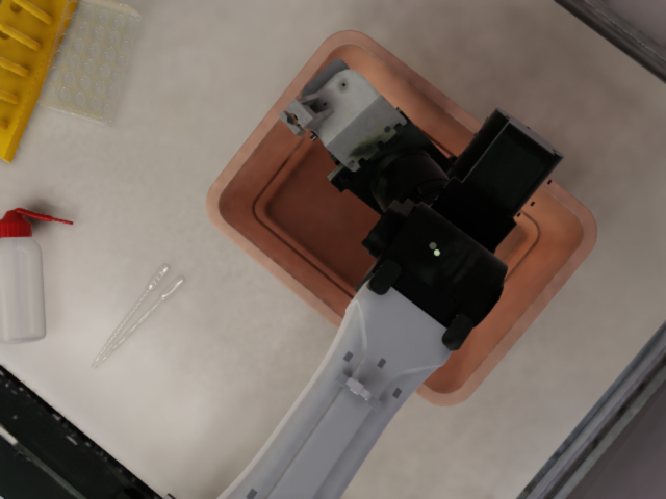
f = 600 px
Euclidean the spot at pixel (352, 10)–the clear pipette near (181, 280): 13.9 inches
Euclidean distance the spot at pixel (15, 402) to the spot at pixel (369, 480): 16.5 inches
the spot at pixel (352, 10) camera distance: 26.0 inches
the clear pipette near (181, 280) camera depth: 26.4 inches
